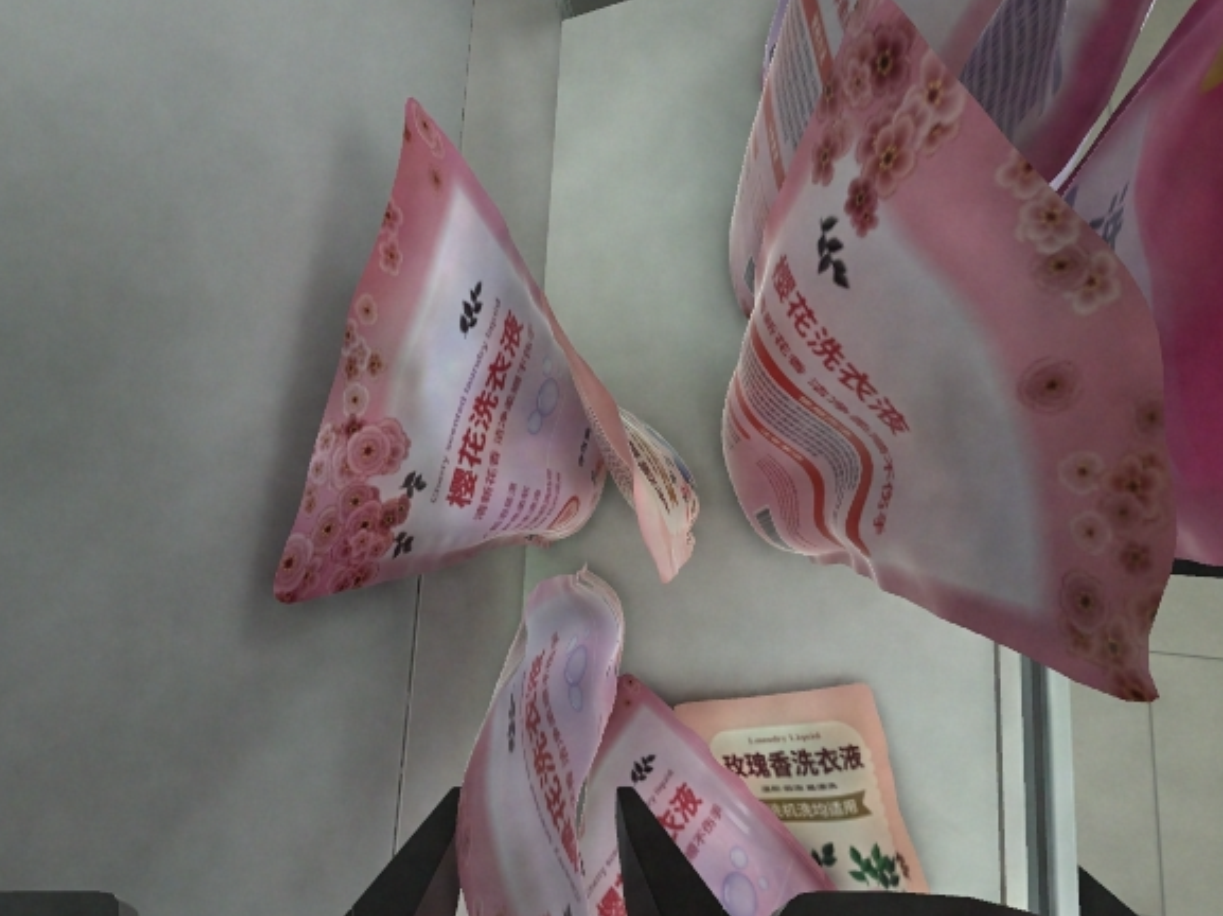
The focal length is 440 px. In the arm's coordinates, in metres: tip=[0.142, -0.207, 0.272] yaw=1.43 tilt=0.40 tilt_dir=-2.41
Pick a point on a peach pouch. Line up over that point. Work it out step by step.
Peach pouch: at (812, 741)
Where the gripper would land: (640, 638)
Gap right in the image: about 0.093 m
Gap up in the image: about -0.044 m
Image right, in the arm's axes = (cos(yaw), sin(yaw)) = (cos(1.43), sin(1.43)) = (0.140, 0.990)
Image up, in the arm's axes = (-sin(yaw), cos(yaw)) = (-0.990, 0.140)
Move = gap right * image right + gap up * image up = 0.093 * (0.140, 0.990) + (-0.044) * (-0.990, 0.140) = (0.057, 0.086) m
Target = tip + move = (0.142, -0.207) + (0.057, 0.086) = (0.199, -0.121) m
Distance to move = sqrt(0.057^2 + 0.086^2) = 0.103 m
Already lined up (within 0.02 m)? 0.103 >= 0.02, so no
